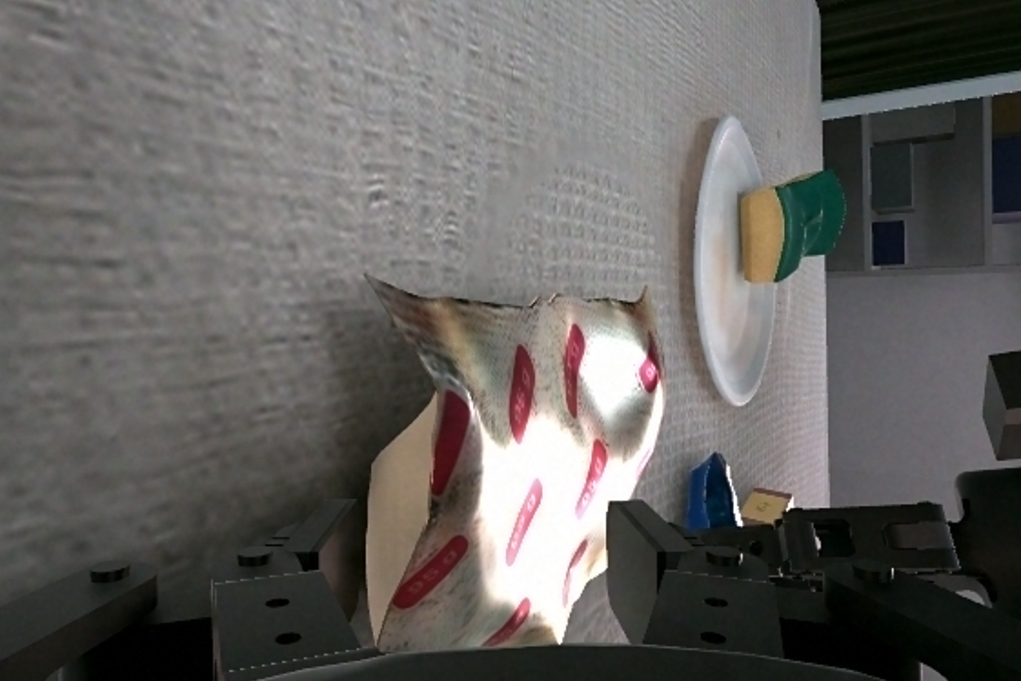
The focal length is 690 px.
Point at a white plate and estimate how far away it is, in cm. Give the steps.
Position in the image: (736, 365)
Opposite edges: (735, 118), (735, 405)
Apparent span = 405 - 118 = 287 px
Actual span ≈ 17.4 cm
Distance from the camera = focal length × actual span / apparent span = 690 × 17.4 / 287 = 41.8 cm
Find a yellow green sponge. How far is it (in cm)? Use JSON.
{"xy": [778, 212], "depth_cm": 42.7}
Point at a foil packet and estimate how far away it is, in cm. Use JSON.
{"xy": [546, 385], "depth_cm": 17.0}
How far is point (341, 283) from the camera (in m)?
0.164
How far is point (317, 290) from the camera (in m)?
0.158
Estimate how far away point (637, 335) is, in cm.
21.3
